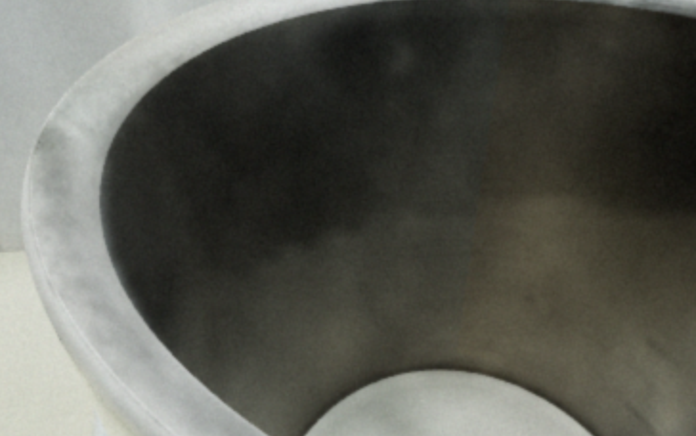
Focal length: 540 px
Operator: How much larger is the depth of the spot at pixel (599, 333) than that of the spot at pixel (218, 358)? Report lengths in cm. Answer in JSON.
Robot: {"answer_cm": 2.0}
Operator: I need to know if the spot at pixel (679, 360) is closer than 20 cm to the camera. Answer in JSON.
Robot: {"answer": true}
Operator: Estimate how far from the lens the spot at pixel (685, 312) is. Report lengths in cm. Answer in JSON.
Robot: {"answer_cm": 7.2}
